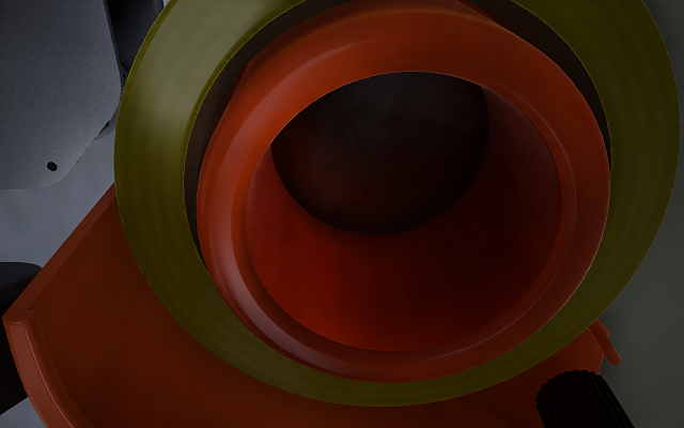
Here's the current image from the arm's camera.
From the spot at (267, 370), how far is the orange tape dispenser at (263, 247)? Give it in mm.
approximately 32 mm

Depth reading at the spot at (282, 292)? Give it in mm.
approximately 105 mm

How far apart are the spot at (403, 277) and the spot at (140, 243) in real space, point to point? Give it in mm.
approximately 59 mm

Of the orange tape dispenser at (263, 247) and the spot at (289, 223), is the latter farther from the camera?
yep

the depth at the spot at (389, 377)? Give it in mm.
approximately 108 mm

